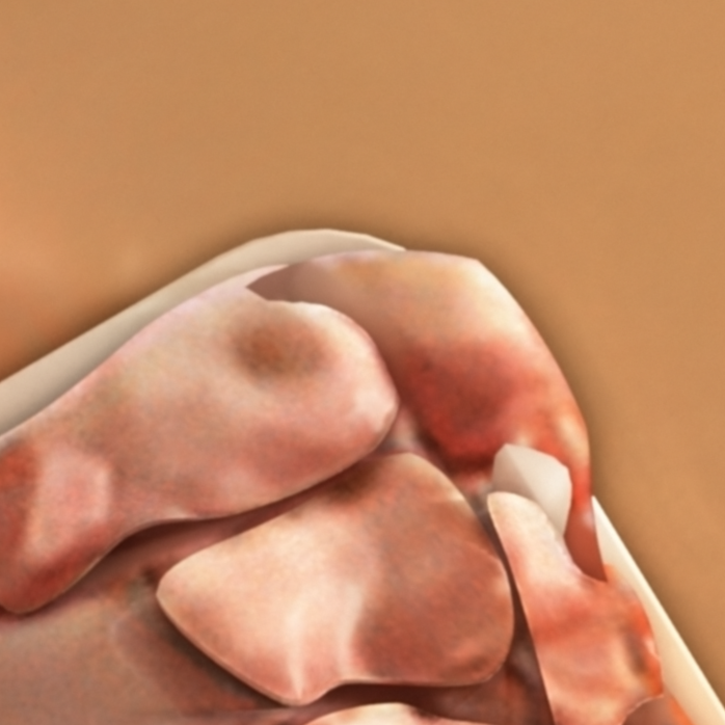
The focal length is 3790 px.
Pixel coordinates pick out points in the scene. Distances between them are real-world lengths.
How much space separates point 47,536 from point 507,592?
0.065 metres

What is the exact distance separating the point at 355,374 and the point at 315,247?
0.071 feet

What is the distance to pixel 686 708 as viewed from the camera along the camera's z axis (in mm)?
541

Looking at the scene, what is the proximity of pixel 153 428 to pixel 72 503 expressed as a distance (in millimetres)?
16

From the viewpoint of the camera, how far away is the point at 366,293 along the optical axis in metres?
0.548

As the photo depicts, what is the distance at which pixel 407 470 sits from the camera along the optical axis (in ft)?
1.785

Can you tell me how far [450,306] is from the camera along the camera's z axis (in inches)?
21.60

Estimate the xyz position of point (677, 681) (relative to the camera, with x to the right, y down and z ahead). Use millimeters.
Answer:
(45, 46, 542)

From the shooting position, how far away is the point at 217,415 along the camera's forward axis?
0.539 meters

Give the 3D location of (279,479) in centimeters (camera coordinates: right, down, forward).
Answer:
(-1.2, 1.7, 54.2)

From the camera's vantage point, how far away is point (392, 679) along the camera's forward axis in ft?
1.741

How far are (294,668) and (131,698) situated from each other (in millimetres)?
24

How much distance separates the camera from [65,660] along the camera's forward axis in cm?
52.8

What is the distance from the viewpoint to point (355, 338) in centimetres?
54.7

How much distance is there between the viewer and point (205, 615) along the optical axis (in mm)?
519

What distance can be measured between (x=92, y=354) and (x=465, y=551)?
62 mm

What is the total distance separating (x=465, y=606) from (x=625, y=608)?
0.078 feet

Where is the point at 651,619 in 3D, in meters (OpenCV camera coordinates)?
(0.042, 0.037, 0.543)
